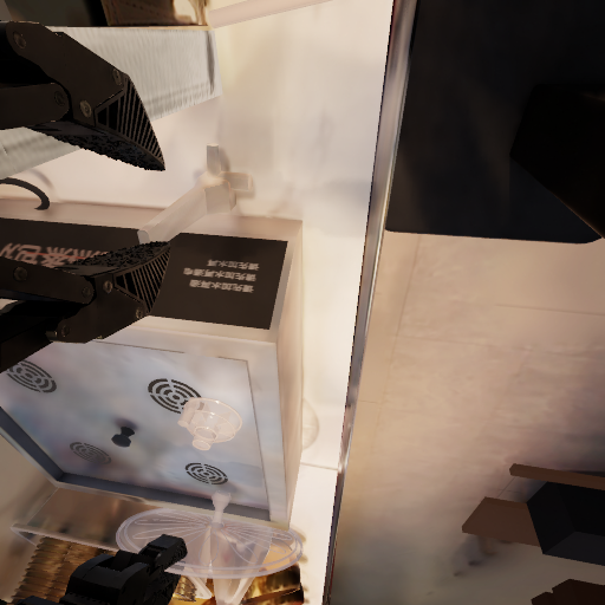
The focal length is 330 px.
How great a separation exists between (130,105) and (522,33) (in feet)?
2.786

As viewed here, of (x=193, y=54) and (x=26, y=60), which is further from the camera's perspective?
(x=193, y=54)

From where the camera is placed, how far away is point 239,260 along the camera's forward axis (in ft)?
1.120

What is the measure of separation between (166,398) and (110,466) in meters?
0.294

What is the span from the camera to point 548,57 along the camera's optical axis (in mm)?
667

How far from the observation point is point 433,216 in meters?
0.904

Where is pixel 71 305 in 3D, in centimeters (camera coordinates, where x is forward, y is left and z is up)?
(11.6, 8.1, -0.1)

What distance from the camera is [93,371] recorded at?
40.7 cm

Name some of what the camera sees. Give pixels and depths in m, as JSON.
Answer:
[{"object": "black power cord", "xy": [45, 197], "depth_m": 0.395}, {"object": "clear lid", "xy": [223, 555], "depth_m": 0.458}, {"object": "small clear plastic fitting", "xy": [214, 425], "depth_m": 0.393}]

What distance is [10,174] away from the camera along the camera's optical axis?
0.443 ft

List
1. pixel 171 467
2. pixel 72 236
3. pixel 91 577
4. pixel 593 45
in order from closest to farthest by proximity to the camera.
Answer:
pixel 91 577 < pixel 72 236 < pixel 171 467 < pixel 593 45

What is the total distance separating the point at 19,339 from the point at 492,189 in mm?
975

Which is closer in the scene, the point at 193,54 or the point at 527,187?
the point at 193,54

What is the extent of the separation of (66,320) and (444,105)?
2.875ft

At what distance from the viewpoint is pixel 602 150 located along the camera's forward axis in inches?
18.85

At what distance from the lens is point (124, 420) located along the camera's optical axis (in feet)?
1.550

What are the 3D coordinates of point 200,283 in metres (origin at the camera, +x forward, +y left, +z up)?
(0.332, 0.102, 0.020)

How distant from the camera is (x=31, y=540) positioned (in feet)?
2.249
